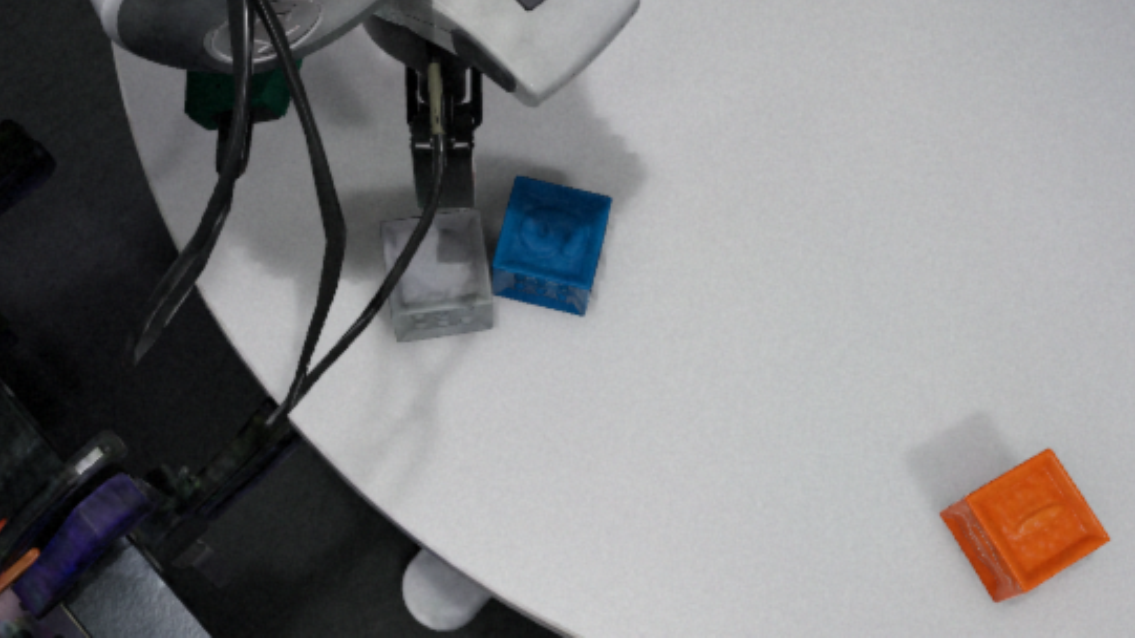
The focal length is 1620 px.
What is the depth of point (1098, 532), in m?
0.81
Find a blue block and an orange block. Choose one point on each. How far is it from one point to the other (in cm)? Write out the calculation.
Blue block: pixel (552, 223), depth ≈ 87.2 cm
Orange block: pixel (1022, 550), depth ≈ 81.4 cm
Gap in the image plane ≈ 28.4 cm
Depth gap = 87.2 − 81.4 = 5.8 cm
Total distance = √(gap in the image plane² + depth gap²) = √(28.4² + 5.8²) = 29.0 cm
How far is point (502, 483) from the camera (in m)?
0.87
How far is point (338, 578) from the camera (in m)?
1.57
